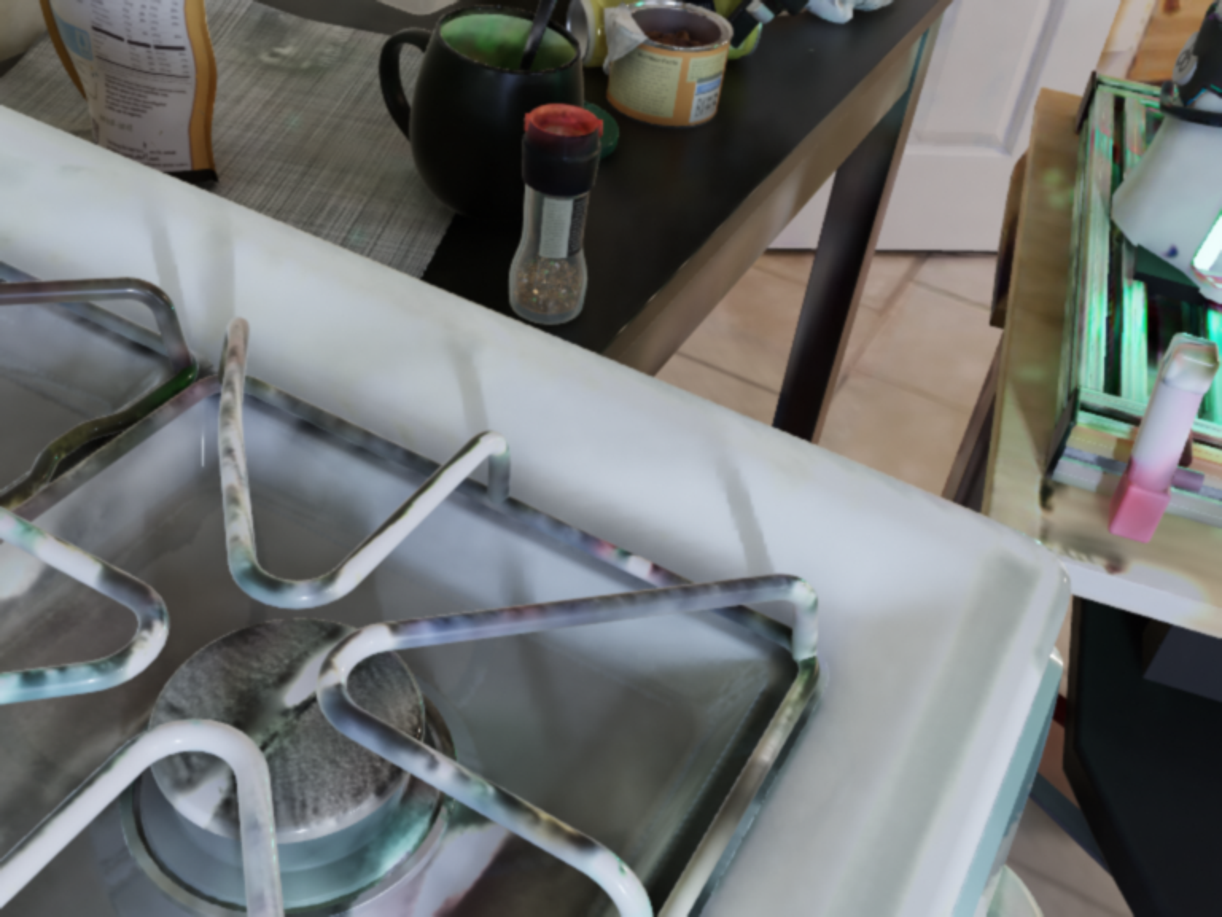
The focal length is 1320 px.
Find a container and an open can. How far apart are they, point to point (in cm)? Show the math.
Container: pixel (570, 140), depth ~ 68.4 cm
Open can: pixel (672, 101), depth ~ 95.1 cm
Difference in the image plane ~ 11.3 cm
Depth difference = 95.1 - 68.4 = 26.7 cm
Distance = sqrt(difference in the image plane**2 + depth difference**2) = sqrt(11.3**2 + 26.7**2) = 29.0 cm
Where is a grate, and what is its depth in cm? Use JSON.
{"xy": [155, 626], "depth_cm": 30.0}
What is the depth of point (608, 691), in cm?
37.3
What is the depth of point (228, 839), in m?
0.302
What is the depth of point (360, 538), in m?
0.407
